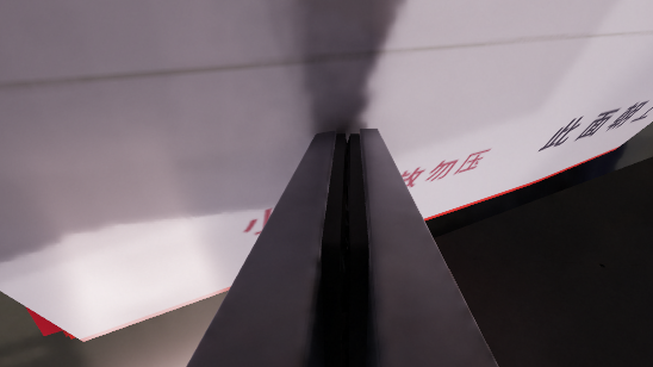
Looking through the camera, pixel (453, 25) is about 6.4 cm away.
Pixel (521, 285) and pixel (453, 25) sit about 28.1 cm from each other.
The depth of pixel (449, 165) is 11.8 cm.
